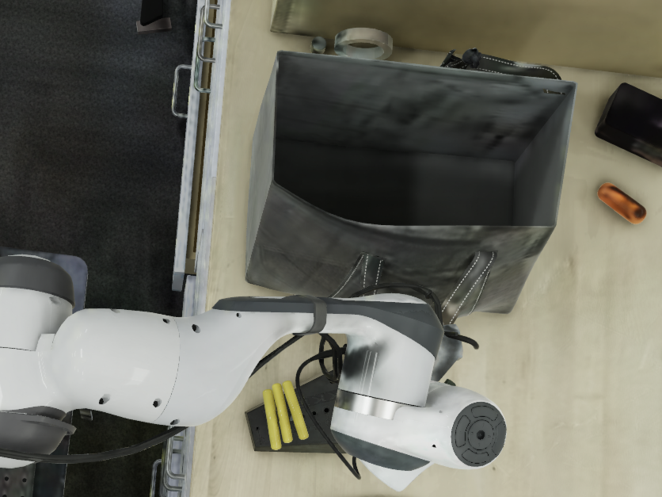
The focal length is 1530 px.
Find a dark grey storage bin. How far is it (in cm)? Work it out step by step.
Location: (339, 147)
Edge pixels: (251, 154), (559, 201)
Apparent span = √((559 − 251)² + (201 − 154)²) = 312 px
Real span ≈ 41.0 cm
Depth = focal length × real span ÷ apparent span = 1530 × 41.0 ÷ 312 = 201.1 cm
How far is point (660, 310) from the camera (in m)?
2.21
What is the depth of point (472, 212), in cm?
220.9
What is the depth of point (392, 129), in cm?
214.2
